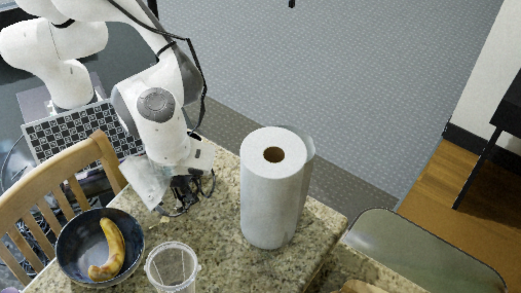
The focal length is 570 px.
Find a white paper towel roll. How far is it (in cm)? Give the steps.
Pixel: (272, 221)
Endpoints: (240, 187), (309, 187)
Size in the image = 309 - 240 = 69 px
Physical size ~ 15.0 cm
Depth = focal length * physical size / size in the image = 570 * 15.0 / 69 = 123.9 cm
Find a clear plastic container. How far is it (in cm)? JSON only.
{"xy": [176, 276], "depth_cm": 121.4}
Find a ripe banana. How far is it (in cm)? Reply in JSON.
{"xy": [111, 236], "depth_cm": 125.5}
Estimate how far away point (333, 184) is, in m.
2.592
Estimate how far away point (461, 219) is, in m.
2.508
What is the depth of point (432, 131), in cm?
279.1
